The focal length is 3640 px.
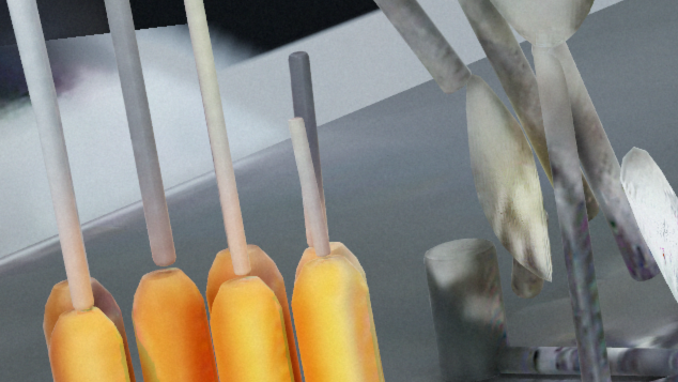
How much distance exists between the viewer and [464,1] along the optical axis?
737 mm

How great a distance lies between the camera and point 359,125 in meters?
1.066

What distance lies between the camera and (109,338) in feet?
1.963

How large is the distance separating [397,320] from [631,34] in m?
0.298

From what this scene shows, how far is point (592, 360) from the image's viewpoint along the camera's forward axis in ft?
2.405

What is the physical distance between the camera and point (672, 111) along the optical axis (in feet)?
3.307

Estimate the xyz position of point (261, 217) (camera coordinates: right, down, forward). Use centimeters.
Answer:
(-2.1, 0.7, 97.4)

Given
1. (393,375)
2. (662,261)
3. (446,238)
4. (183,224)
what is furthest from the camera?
(183,224)

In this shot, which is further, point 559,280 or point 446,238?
point 446,238

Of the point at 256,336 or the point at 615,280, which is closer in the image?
the point at 256,336

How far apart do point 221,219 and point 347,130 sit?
0.306 ft

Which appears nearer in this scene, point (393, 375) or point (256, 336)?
point (256, 336)

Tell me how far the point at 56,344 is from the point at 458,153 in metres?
0.417

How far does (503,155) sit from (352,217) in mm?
201

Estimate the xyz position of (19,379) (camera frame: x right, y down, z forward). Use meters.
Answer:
(-0.075, 0.044, 0.857)

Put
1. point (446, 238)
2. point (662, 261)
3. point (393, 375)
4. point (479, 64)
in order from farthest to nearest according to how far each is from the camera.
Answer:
1. point (479, 64)
2. point (446, 238)
3. point (393, 375)
4. point (662, 261)

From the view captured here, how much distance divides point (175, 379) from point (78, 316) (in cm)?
2.3

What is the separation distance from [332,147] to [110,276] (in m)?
0.123

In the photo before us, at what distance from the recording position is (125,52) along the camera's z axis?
23.67 inches

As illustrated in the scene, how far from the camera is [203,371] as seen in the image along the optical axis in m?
0.612

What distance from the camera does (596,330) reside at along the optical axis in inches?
28.81

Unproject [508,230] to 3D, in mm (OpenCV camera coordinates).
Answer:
(36, 8, 770)

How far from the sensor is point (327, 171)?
1.014m
